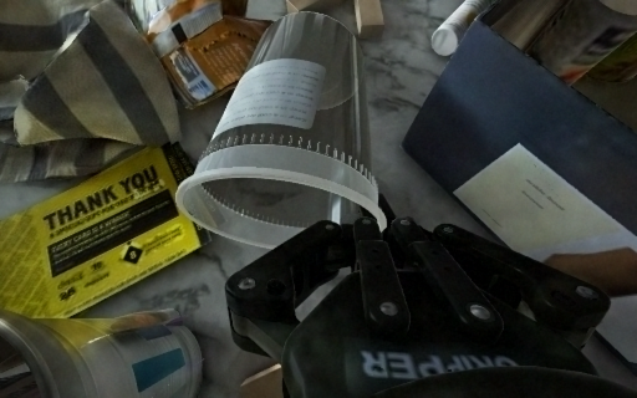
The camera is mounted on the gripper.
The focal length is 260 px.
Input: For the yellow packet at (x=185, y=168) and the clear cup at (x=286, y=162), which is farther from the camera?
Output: The yellow packet
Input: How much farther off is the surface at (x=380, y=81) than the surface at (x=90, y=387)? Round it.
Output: About 0.18m
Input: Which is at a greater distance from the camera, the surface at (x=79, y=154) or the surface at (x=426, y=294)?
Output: The surface at (x=79, y=154)
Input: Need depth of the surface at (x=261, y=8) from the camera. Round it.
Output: About 0.29m
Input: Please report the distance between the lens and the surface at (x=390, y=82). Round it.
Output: About 0.26m
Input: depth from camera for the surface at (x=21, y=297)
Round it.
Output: About 0.19m
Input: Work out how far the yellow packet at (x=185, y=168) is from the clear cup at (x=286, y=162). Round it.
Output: About 0.16m
